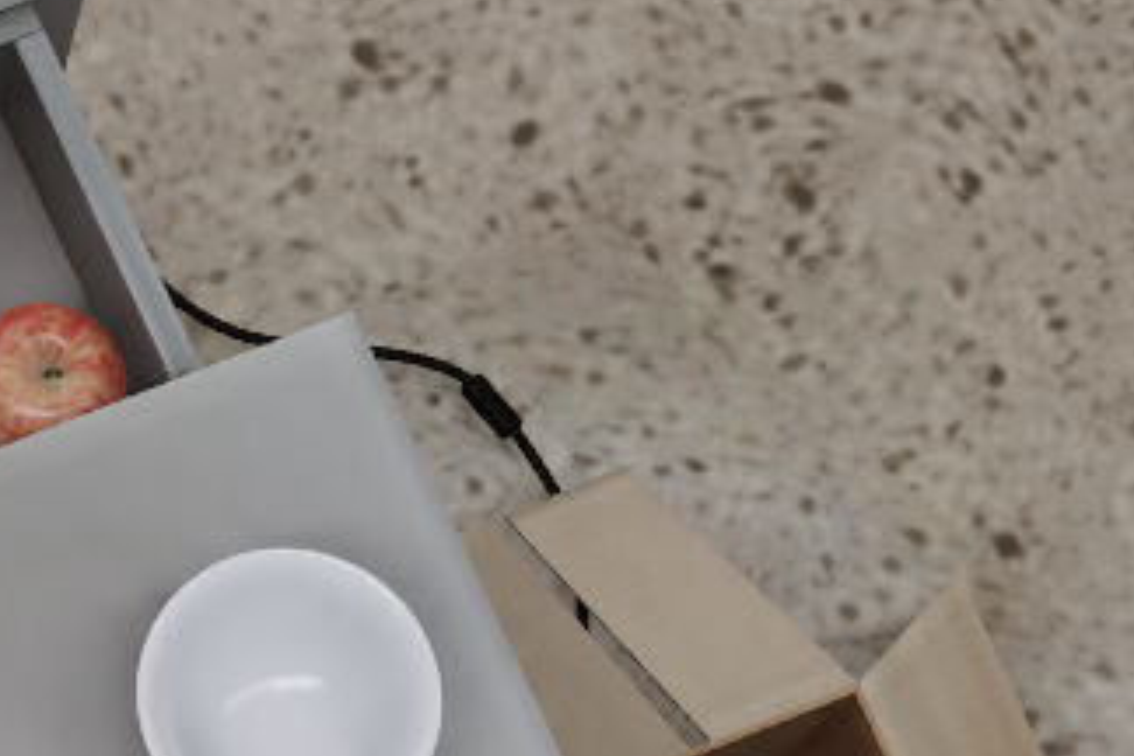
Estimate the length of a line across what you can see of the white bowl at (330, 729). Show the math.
Physical size ≈ 12.2 cm
Edge pixels: (137, 698), (440, 698)
Size in pixels = 440 − 137 = 303 px
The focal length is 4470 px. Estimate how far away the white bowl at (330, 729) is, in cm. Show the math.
Distance from the camera = focal length × physical size ÷ size in pixels = 4470 × 12.2 ÷ 303 = 180.0 cm
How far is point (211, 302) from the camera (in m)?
2.722
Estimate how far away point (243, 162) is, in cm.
274.6
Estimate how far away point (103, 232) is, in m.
2.039
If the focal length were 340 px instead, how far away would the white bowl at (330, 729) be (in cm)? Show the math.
Distance from the camera = focal length × physical size ÷ size in pixels = 340 × 12.2 ÷ 303 = 13.7 cm
